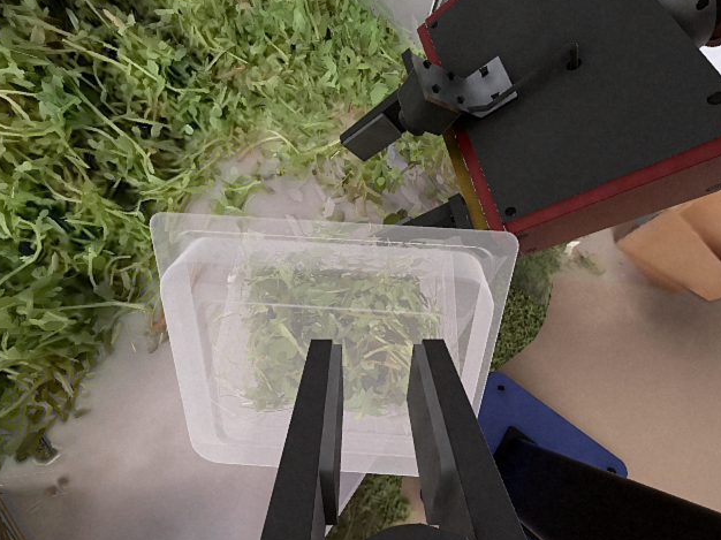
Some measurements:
How big is the depth gap between the spot at (714,199) and the spot at (141,120)? I need it in mm. Answer in a sentence. My estimate is 648 millimetres.
Compute the depth of the spot at (70,173) in camera coordinates. I need it in mm. Tell me briefly. 210 millimetres or so.
What is the Euclidean distance between the spot at (366,197) and the spot at (141,120)? I need it in mm. Tell me briefly. 192 millimetres
What's the camera depth reading for the spot at (487,203)? I need it in mm. Tell me briefly. Somewhere near 138 millimetres.
Could you check which is nearer to the camera, the spot at (95,154) or the spot at (564,113)? Answer in a sentence. The spot at (564,113) is closest.
From this vantage point, how far off is the spot at (366,197)? I need it in mm. Tell me briefly. 239 millimetres from the camera.
